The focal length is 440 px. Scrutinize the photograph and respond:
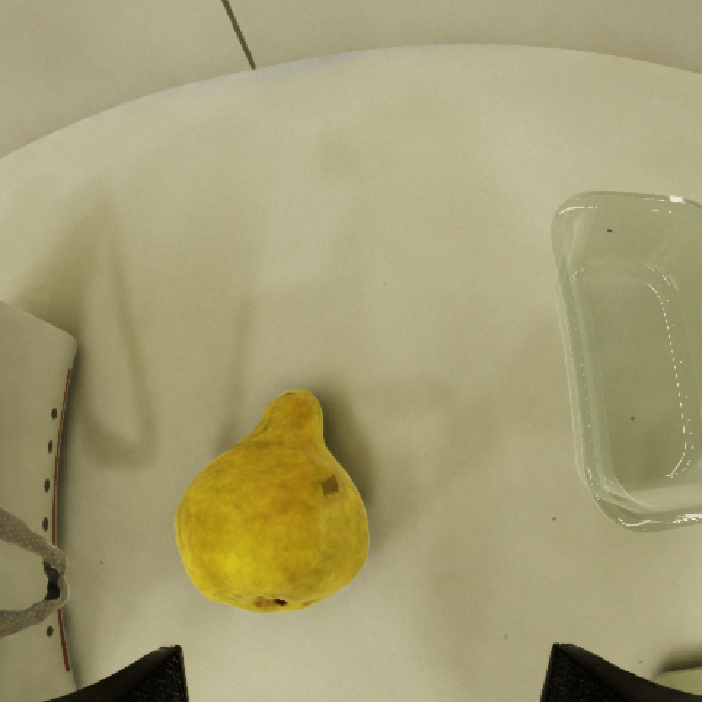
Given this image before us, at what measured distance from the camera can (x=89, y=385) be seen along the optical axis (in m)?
0.235

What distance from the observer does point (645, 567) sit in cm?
15.6

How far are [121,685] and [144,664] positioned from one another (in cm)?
1.2

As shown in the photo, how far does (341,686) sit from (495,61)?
39.6 cm

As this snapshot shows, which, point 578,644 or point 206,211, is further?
point 206,211

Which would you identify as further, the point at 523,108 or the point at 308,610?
the point at 523,108

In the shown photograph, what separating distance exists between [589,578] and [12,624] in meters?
0.240

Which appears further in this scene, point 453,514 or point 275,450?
point 453,514

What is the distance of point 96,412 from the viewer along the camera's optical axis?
22.8 centimetres

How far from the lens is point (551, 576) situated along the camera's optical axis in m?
0.165

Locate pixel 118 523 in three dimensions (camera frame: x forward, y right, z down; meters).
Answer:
(0.205, -0.127, 0.092)

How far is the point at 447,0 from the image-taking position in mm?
240

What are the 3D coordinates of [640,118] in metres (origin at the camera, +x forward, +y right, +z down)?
(0.232, 0.198, -0.165)

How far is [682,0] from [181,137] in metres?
0.396

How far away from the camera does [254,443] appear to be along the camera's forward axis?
16.1 cm

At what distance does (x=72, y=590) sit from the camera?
0.197m

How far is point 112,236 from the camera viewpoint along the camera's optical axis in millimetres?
268

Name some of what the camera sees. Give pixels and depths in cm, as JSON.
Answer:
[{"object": "clear container", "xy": [644, 453], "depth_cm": 16.9}, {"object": "yellow fruit", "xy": [236, 510], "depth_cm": 13.2}]
